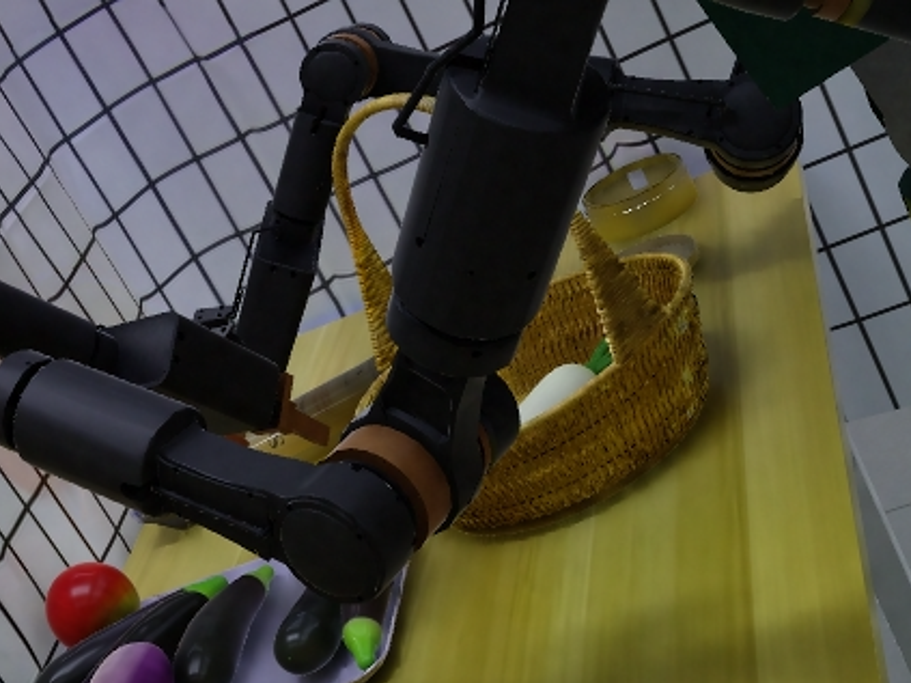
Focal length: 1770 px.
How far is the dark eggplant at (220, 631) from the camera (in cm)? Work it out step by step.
True size ≈ 4.0 cm
Endpoints: (191, 620), (245, 641)
Size in the image = √((245 − 191)² + (641 − 620)²) = 58 px
Distance from the camera = focal length × true size / size in the image = 1770 × 4.0 / 58 = 122.1 cm
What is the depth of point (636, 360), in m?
1.14
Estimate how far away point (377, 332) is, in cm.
132.8
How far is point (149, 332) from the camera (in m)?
1.07
